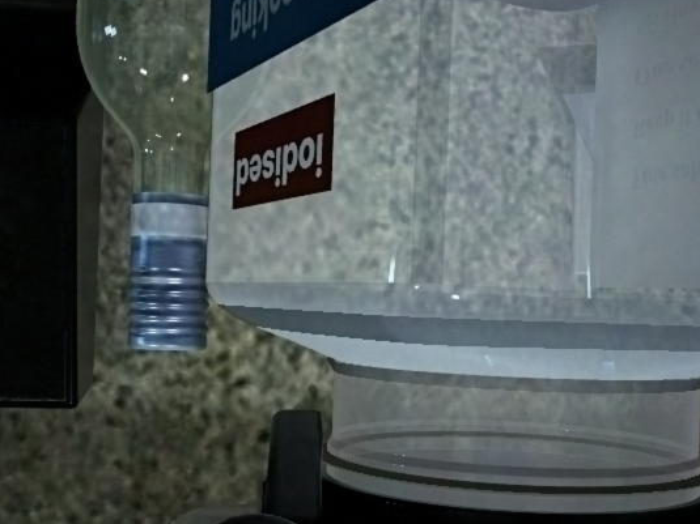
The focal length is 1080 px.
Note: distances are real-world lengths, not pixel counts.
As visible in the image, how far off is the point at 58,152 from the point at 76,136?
0.011 metres

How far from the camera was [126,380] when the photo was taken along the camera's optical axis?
1.989 feet

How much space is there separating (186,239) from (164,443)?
0.241 m

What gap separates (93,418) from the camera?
1.980 feet

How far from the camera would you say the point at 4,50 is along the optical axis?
54.4 centimetres

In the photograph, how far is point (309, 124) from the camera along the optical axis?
129 mm

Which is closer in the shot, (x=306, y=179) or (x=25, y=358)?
(x=306, y=179)

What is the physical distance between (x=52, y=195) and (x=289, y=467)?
0.401 meters

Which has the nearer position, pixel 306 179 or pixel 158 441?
pixel 306 179

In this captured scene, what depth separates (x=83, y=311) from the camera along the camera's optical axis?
1.797ft

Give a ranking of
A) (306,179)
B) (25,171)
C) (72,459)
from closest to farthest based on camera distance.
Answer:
(306,179), (25,171), (72,459)

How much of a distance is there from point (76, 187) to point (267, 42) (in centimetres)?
39.0

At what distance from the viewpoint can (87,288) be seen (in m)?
0.559

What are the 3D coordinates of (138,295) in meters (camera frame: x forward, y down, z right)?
(0.398, 0.012, -0.077)

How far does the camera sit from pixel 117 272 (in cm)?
60.9

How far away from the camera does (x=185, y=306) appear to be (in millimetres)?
395

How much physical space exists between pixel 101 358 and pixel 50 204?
12.3cm

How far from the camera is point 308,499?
0.426 feet

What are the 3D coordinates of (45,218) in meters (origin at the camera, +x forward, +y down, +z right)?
(0.515, -0.020, -0.144)

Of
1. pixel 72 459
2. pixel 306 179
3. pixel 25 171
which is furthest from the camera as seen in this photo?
pixel 72 459

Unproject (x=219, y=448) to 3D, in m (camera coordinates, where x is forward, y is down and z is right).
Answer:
(0.609, 0.105, -0.074)

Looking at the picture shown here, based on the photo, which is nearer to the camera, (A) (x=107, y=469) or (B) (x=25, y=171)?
(B) (x=25, y=171)

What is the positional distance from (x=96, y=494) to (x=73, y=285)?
0.141m
